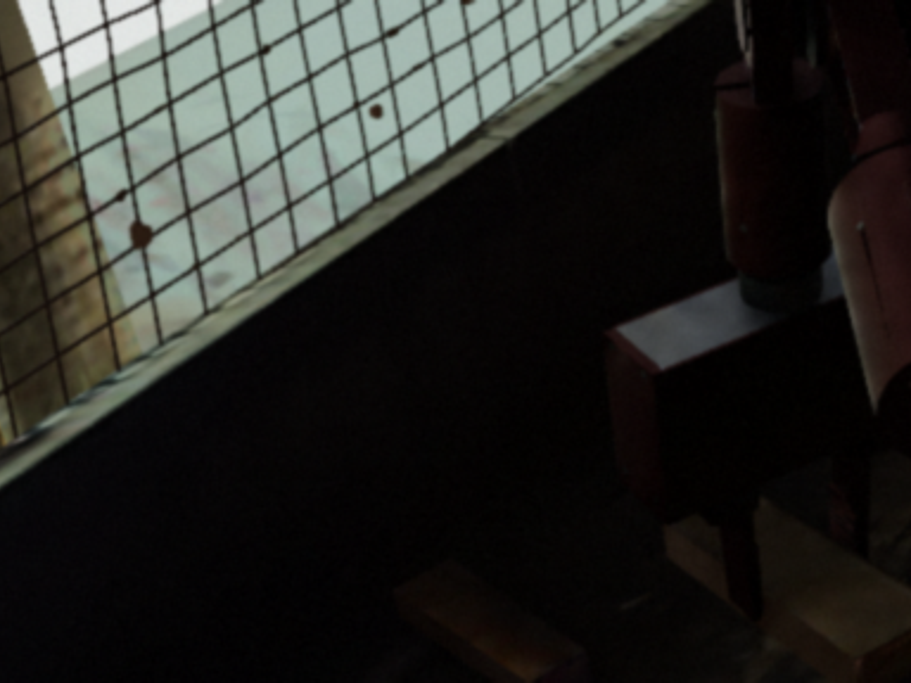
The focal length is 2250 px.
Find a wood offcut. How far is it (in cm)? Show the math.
Pixel: (478, 605)
Opposite edges: (470, 666), (514, 601)
Size in pixels = √((514 − 470)² + (666 − 601)²) = 78 px
Actual size ≈ 4.6 cm
Depth = focal length × actual size / size in pixels = 2250 × 4.6 / 78 = 132.7 cm
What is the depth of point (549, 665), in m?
1.205
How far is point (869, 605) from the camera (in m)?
1.043
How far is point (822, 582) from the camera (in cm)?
107.0
